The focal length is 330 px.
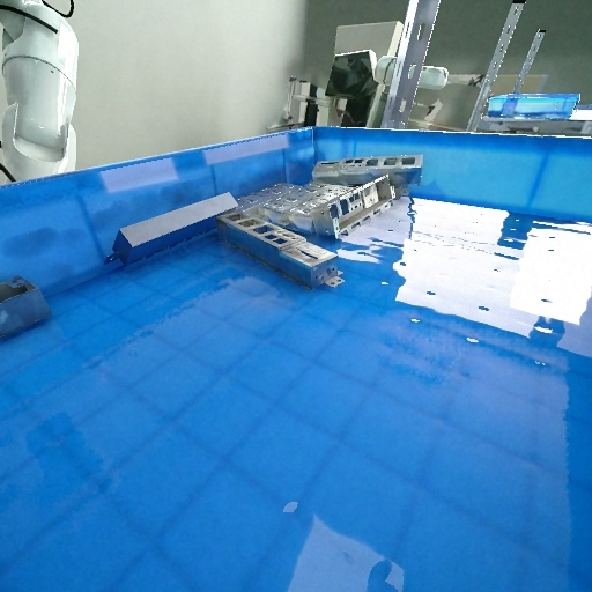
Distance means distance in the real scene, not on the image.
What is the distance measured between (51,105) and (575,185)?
0.687 m

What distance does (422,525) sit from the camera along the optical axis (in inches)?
4.15

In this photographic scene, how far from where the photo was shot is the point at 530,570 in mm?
96

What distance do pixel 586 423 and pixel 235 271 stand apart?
216 millimetres

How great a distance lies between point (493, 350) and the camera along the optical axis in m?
0.173

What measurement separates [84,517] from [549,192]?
1.430ft

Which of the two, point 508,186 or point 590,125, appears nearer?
point 508,186

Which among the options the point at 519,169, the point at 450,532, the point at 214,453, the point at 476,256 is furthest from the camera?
the point at 519,169

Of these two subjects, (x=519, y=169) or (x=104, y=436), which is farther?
(x=519, y=169)

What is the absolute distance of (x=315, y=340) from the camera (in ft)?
0.594

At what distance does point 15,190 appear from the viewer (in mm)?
204

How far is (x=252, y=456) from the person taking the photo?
126 millimetres

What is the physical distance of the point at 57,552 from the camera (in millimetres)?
102

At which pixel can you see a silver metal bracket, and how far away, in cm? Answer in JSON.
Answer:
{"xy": [135, 250], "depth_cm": 24.8}

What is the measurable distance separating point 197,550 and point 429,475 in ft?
0.268

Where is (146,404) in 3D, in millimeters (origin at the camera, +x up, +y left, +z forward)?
(-49, 68, 149)

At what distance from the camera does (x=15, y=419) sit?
0.144 metres

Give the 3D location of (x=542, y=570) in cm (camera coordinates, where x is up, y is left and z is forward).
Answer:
(-8.0, -7.2, 9.6)
